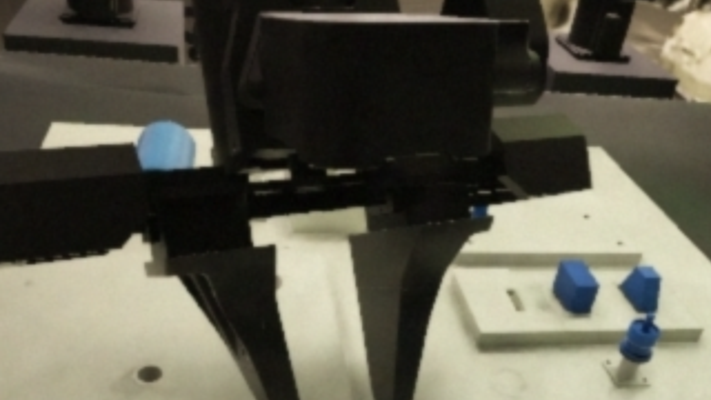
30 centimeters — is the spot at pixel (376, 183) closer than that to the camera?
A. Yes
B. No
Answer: A
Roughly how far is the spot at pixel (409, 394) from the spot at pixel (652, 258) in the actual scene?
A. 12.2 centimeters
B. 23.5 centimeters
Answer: B
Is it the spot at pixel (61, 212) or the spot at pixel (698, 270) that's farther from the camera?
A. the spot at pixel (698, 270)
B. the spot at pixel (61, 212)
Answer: A
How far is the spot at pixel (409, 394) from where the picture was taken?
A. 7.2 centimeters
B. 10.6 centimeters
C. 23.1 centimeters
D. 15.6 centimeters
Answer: C
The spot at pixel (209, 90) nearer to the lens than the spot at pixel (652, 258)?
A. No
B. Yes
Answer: B
